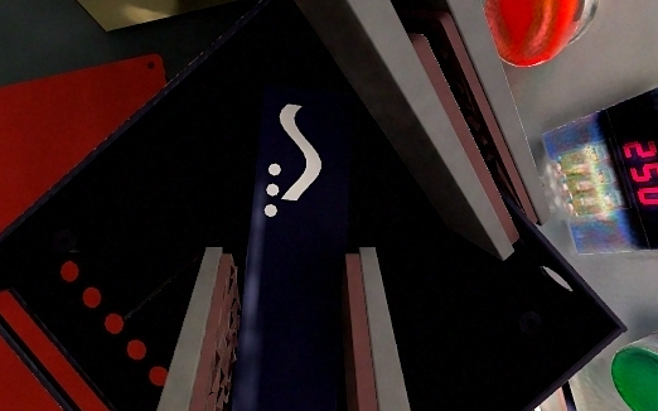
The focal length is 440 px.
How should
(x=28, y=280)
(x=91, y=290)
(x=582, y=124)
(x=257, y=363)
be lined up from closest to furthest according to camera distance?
(x=257, y=363) < (x=28, y=280) < (x=582, y=124) < (x=91, y=290)

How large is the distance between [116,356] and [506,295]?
108mm

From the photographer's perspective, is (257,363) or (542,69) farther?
(542,69)

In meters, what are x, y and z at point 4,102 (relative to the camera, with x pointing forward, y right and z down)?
(0.700, -0.536, -0.169)

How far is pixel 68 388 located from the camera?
659mm

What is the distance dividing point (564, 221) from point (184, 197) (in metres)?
0.154

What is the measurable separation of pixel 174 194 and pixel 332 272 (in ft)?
0.166

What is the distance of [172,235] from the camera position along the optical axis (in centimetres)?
11.9

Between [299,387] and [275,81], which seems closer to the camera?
[299,387]

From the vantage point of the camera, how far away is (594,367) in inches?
7.41

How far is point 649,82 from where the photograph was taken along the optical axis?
0.146 meters

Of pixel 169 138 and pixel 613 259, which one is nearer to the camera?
pixel 169 138

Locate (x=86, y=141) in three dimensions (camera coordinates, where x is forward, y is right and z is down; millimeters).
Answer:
(699, -398, -104)

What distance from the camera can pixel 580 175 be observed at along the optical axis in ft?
0.553

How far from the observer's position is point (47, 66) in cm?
98.6

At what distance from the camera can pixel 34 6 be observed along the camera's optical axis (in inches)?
39.34

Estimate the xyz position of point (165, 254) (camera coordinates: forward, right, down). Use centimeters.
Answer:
(11.8, -4.5, 1.3)

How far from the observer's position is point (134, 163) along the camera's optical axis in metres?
0.114

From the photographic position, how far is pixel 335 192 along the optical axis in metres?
0.105

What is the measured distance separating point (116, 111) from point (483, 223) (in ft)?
2.426

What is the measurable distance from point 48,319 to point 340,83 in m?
0.101

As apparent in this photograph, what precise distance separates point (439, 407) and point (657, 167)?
10.3cm

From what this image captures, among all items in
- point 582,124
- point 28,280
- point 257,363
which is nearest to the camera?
point 257,363
